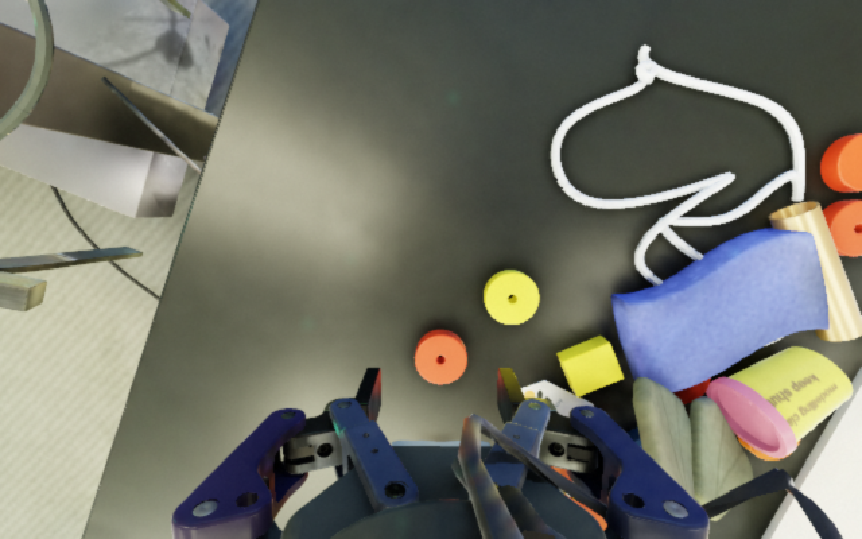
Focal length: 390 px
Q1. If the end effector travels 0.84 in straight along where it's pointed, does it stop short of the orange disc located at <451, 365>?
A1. Yes.

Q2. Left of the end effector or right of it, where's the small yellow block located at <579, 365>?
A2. Right.

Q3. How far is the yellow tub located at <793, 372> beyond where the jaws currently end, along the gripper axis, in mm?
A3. Around 21 mm.

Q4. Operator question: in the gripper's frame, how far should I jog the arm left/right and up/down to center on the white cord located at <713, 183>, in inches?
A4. 6.6 in right, 4.2 in up.

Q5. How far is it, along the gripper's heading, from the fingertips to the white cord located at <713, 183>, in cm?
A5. Around 4.7 cm.

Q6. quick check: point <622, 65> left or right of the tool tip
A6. Right.

